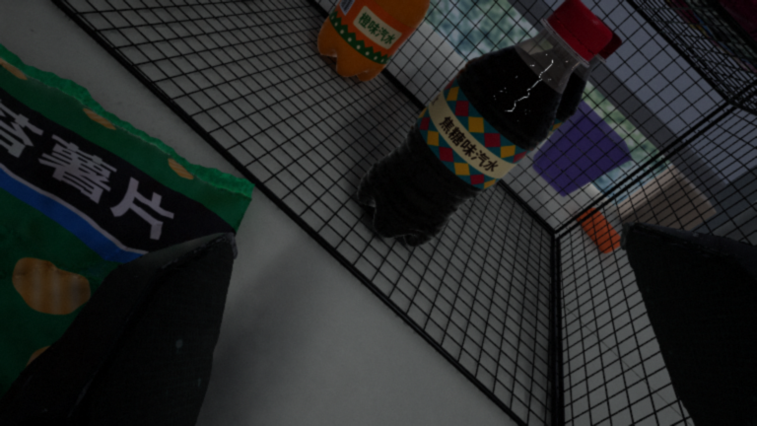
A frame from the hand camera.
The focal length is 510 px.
### If the gripper were to line up with the cola bottle at pixel (499, 84), would it shift left or right?
right

### Question for the scene: gripper goes 8 cm ahead in its facing direction — is the black wire rack at pixel (714, 4) still beyond it? Return a boolean.
true

### What's the offset between my fingertips and point (563, 32), per axis of my own frame in cm?
7.3 to the right, 0.9 up, 15.6 forward

### Which gripper-frame move puts the fingers right at point (190, 7) in cm?
13.4 to the left, 0.2 up, 26.1 forward

### How would you describe where point (11, 43) is, relative to the fingers, on all three gripper axes in cm?
16.8 to the left, 0.8 up, 13.4 forward

